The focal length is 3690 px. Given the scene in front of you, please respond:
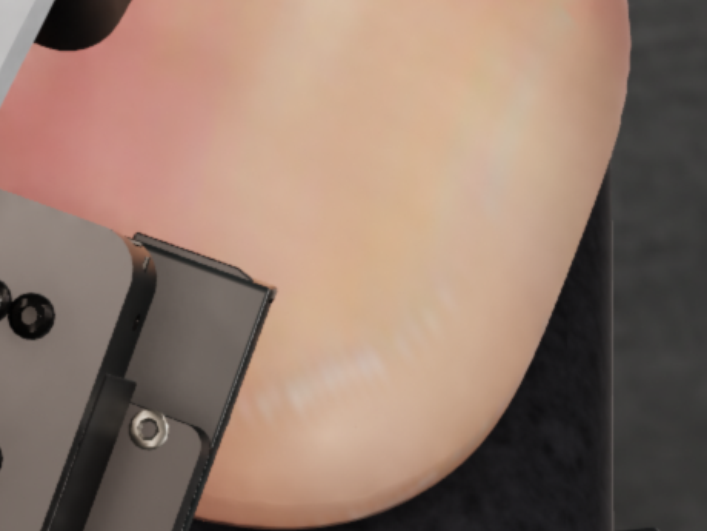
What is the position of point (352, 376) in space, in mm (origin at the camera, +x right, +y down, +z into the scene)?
(0, 17, 559)

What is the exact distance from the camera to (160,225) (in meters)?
0.550

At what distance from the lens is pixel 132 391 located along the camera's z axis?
1.564 feet

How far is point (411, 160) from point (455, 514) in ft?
0.197

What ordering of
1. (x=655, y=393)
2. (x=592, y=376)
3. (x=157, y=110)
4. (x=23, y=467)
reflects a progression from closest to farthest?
(x=23, y=467) → (x=157, y=110) → (x=592, y=376) → (x=655, y=393)

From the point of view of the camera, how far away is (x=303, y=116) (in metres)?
0.555

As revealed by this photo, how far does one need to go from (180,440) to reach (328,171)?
88 mm

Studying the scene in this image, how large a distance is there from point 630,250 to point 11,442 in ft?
2.383

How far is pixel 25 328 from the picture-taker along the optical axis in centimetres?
46.0

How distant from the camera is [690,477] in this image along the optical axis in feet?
3.723

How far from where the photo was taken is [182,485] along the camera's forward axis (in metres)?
0.477

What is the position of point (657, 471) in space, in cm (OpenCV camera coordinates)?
(9.3, 6.3, 113.5)

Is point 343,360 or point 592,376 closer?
point 343,360

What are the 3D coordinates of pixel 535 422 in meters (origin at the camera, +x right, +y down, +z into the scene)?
(0.030, 0.025, 0.598)

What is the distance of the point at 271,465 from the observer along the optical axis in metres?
0.563

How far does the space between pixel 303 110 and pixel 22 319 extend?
4.14 inches

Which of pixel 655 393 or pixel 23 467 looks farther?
pixel 655 393

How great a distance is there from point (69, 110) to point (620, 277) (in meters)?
0.633

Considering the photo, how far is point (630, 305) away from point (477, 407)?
593mm

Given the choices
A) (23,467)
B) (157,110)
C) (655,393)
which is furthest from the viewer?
(655,393)

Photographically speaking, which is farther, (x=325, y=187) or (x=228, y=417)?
(x=325, y=187)

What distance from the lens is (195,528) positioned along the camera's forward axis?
0.579 metres

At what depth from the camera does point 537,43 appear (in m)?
0.581
